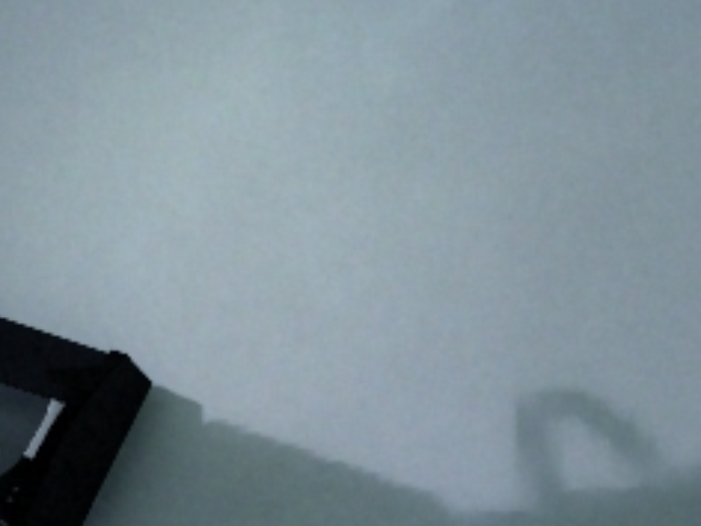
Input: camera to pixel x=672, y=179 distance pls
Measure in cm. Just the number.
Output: 37.3
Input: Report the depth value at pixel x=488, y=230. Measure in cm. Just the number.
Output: 37.5
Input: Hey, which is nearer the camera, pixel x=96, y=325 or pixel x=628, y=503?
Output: pixel x=628, y=503
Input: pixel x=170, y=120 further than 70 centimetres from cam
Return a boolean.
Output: False
